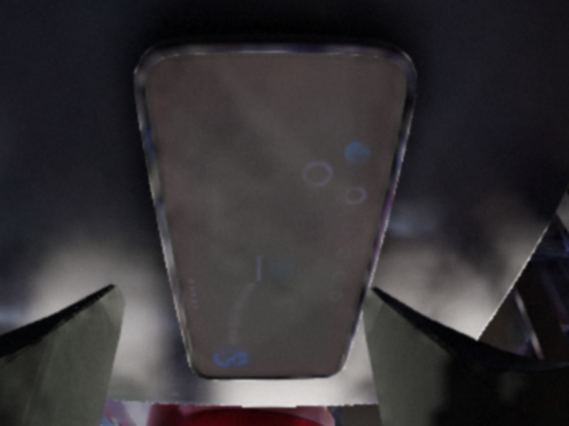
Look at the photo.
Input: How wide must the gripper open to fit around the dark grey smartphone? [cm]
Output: about 7.7 cm
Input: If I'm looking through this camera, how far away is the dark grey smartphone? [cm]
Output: about 11.5 cm
